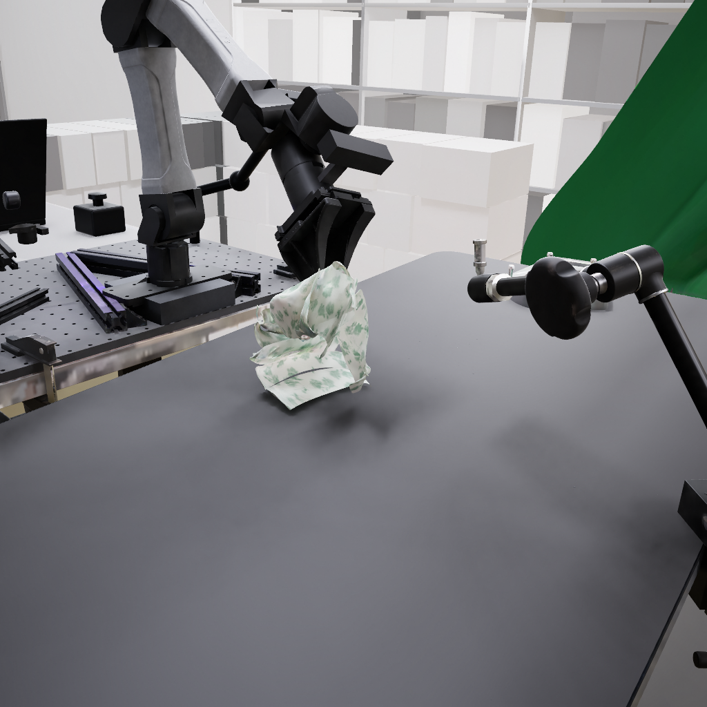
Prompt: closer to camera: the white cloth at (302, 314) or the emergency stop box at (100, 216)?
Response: The white cloth.

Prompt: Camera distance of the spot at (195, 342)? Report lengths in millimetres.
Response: 1146 mm.

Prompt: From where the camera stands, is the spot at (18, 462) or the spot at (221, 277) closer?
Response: The spot at (18, 462).

